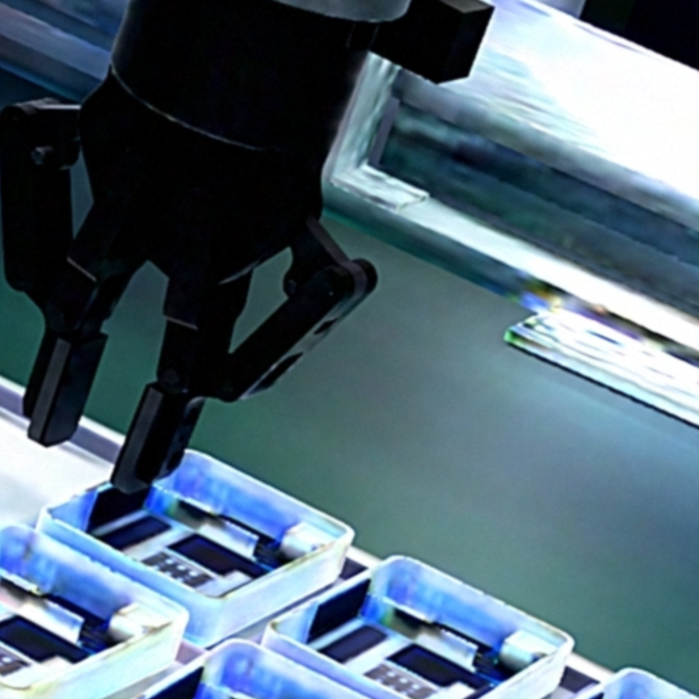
lens-to-spot at (130, 678) distance = 1.22 meters
camera range to the spot at (171, 83) = 1.24 meters
distance from camera to the spot at (321, 453) = 1.59 meters
depth of the spot at (526, 215) = 1.91 meters
